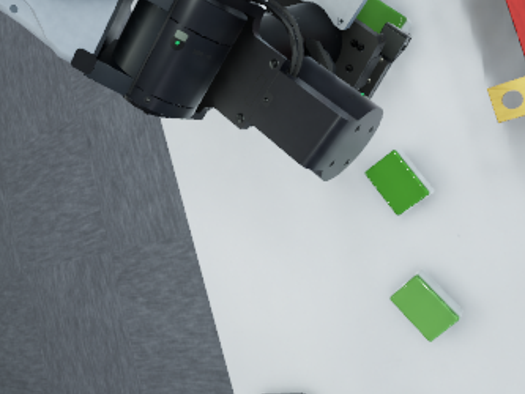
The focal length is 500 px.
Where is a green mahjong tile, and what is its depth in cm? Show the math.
Position in the image: (405, 188)
Opposite edges: (380, 159), (416, 203)
Span in pixels = sqrt((416 - 380)**2 + (203 - 159)**2) = 57 px
True span ~ 5.1 cm
Depth = focal length * true span / span in pixels = 500 * 5.1 / 57 = 44.7 cm
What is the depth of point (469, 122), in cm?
45.9
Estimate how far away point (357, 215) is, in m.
0.519
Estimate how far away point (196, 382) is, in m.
1.583
